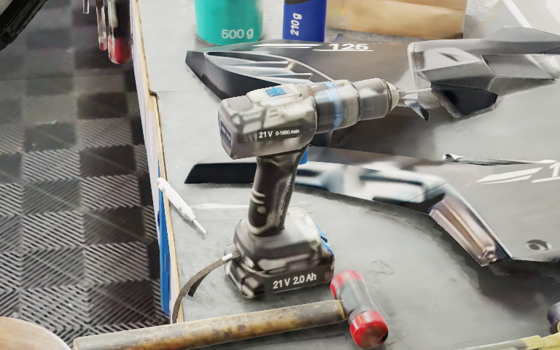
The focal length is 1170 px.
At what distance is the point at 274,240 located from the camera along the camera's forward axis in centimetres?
125.0

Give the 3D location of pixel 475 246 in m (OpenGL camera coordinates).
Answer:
(0.219, -0.080, -1.311)

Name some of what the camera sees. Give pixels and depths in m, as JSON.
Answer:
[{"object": "red faced mallet", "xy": [177, 334], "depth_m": 1.183}, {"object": "motorcycle side cover", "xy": [527, 203], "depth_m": 1.375}, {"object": "grey cordless drill", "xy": [289, 115], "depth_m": 1.163}]

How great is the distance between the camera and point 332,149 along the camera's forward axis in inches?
58.94

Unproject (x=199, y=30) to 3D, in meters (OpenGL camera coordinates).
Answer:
(-0.124, 0.221, -1.789)

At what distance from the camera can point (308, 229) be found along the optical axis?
1.27m

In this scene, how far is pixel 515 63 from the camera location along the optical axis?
170.1 centimetres

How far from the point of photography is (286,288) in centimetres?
127.5

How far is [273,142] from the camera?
117.1 cm

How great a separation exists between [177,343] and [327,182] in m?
0.34

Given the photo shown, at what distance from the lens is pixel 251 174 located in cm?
145.1

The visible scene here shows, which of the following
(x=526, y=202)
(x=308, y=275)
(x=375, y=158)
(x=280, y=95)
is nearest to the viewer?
(x=280, y=95)

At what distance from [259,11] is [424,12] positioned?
0.844 ft

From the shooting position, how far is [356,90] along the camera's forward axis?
3.935ft

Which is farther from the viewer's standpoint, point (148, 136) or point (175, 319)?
point (148, 136)

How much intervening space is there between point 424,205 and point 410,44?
0.32m

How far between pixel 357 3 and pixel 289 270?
676 millimetres

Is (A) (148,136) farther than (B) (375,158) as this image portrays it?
Yes
